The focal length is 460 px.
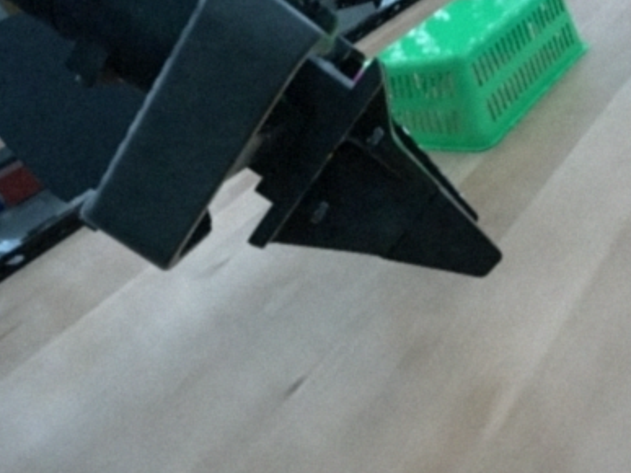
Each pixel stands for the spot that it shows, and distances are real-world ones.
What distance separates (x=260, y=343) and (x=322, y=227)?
4.61 inches

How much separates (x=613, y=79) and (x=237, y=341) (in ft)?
0.93

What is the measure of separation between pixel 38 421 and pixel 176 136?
0.25m

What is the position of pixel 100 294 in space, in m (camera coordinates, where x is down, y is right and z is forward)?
(0.042, -0.156, 0.361)

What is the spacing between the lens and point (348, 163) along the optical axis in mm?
136

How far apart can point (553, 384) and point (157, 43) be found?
0.17 meters

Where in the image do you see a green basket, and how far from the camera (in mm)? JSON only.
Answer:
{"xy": [509, 17], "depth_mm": 282}

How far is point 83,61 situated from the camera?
145 mm

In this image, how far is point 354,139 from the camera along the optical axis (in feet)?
0.42

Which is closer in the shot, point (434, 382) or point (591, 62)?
point (434, 382)

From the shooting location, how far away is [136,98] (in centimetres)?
151.2

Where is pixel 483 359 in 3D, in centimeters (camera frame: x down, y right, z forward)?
(4.6, 6.3, 17.1)

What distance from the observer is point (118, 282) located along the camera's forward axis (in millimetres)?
363

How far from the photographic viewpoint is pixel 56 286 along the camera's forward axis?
410 mm

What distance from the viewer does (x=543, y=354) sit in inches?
6.34

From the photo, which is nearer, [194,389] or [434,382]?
[434,382]

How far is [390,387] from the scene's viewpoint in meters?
0.18

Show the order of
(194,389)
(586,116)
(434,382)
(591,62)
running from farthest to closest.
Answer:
(591,62), (586,116), (194,389), (434,382)
